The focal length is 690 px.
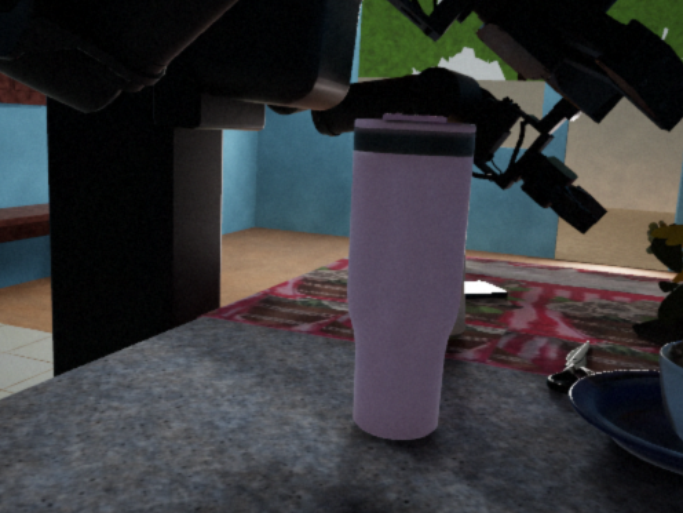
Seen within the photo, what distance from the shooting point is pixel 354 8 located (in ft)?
2.70

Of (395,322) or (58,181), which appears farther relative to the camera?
(58,181)

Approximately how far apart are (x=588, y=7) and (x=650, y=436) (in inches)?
13.85

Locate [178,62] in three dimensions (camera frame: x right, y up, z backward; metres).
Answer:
(-0.180, 0.214, -0.765)

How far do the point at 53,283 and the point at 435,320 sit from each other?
0.59 metres

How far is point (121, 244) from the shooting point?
2.786 feet

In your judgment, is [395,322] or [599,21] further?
[395,322]

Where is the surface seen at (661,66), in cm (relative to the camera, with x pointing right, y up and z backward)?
(16.0, 9.4, -34.6)

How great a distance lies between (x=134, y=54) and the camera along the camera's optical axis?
493 millimetres

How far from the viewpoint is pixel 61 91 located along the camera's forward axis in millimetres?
554

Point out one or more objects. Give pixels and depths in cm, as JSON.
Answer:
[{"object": "lilac lidded tumbler", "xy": [402, 384], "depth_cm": 51.7}, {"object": "flower pot", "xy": [675, 236], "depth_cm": 46.4}, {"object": "black handled scissors", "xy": [577, 356], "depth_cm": 74.1}]

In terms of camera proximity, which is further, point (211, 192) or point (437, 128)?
point (211, 192)

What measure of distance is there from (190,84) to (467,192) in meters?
0.39

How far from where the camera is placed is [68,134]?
0.85 m

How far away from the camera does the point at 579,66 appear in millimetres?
386

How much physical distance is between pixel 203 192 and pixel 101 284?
6.80 inches

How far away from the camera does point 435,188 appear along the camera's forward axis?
1.582 ft

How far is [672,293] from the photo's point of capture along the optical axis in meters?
0.53
